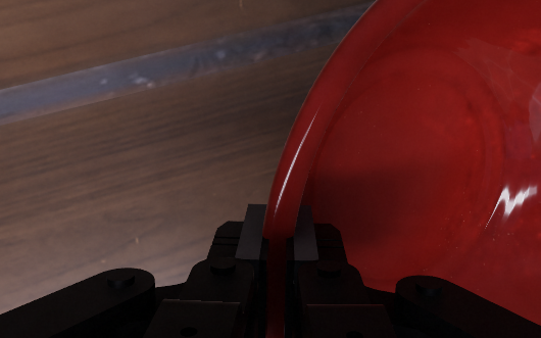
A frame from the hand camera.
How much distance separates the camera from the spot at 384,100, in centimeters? 20.2 centimeters
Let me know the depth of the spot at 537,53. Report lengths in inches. 8.0 inches
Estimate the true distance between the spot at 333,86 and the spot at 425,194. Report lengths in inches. 4.2 inches
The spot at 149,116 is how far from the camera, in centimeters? 36.1 centimeters
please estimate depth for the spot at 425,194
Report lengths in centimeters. 22.0 centimeters
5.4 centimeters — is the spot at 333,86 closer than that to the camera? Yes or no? no
